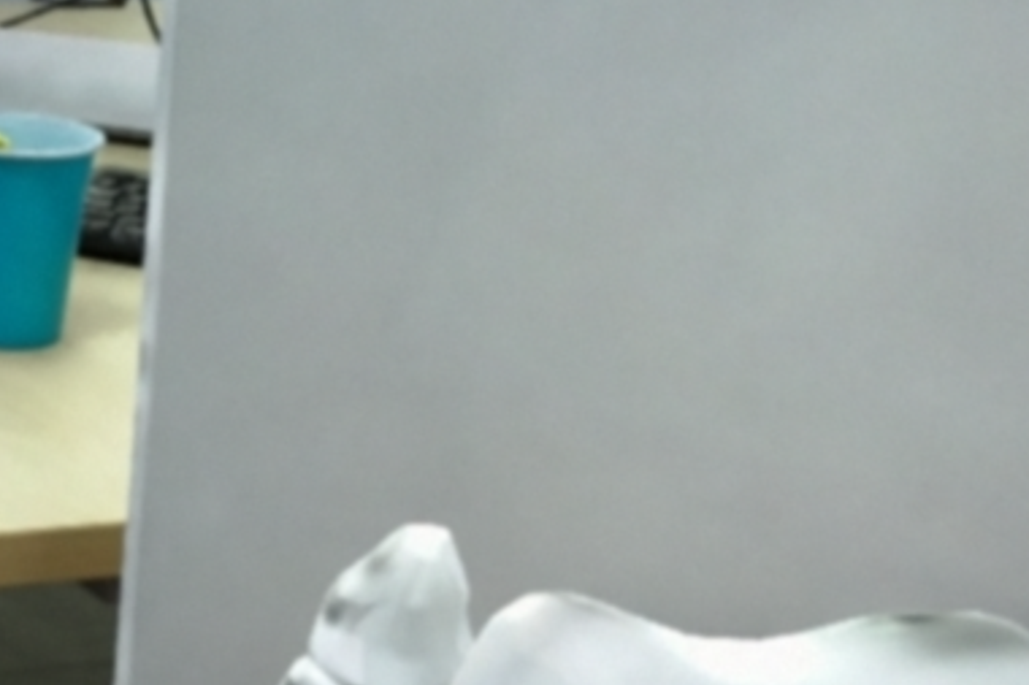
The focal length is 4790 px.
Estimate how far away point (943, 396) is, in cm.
240.0
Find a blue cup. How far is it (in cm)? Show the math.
Location: (17, 220)
Endpoints: (17, 113), (17, 351)
Size in the image = 351 - 113 = 238 px
Real size ≈ 14.0 cm
Depth = focal length × real size / size in the image = 4790 × 14.0 / 238 = 281.8 cm
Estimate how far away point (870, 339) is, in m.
2.363
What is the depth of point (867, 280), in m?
2.353
